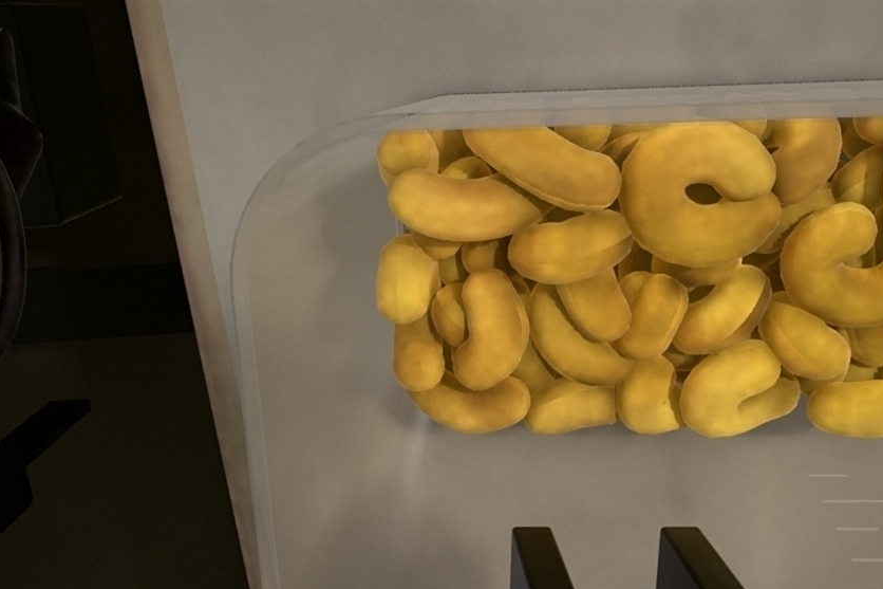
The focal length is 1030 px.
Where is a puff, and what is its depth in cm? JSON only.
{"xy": [500, 299], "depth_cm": 24.9}
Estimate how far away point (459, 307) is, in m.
0.257
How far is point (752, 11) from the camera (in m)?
0.263
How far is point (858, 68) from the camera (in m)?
0.266
